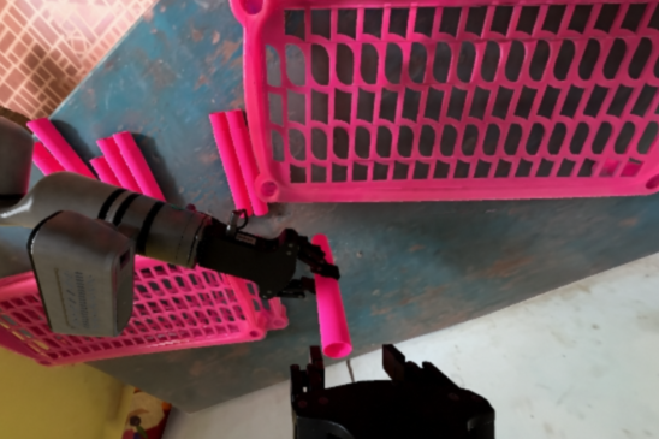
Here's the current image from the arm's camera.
The surface at (x=387, y=85) lies to the gripper's right.
As shown by the wrist cam, the gripper reaches the surface at (x=387, y=85) in aim by moving up.
The off-center distance of the pink tube leg near (x=327, y=294) from the gripper centerline is 0.6 cm to the left.
For a straight-on approach to the surface at (x=529, y=52), shift the end effector 24.2 cm to the right and 31.1 cm up.
Along the tool axis, the surface at (x=387, y=85) sits beyond the tool tip by 12.5 cm.
The distance from the camera to the pink tube leg near (x=327, y=294) comes out to 25.2 cm.
